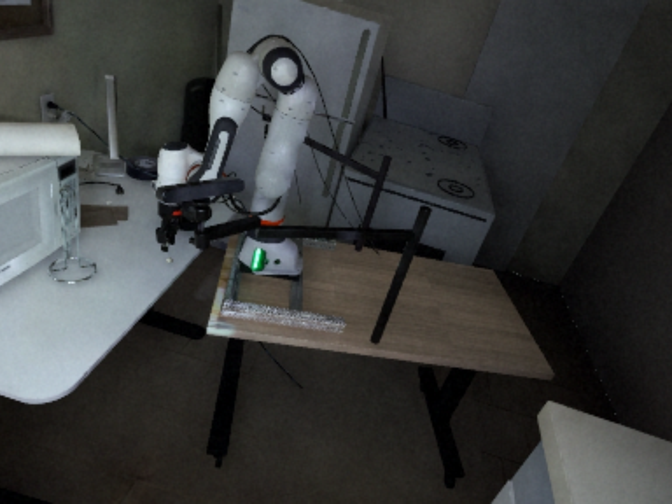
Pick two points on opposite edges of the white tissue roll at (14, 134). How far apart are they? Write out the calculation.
Actual size ≈ 8.9 cm
Endpoints: (14, 122), (14, 155)
Size in pixels = 155 − 122 = 33 px
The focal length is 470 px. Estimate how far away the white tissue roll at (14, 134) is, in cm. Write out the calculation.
Distance from the camera = focal length × actual size / size in pixels = 470 × 8.9 / 33 = 126.8 cm
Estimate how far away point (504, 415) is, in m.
2.398
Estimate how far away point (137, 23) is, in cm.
225.8
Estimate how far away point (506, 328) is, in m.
1.726
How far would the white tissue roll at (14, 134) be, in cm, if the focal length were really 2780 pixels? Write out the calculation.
Distance from the camera = focal length × actual size / size in pixels = 2780 × 8.9 / 33 = 749.8 cm
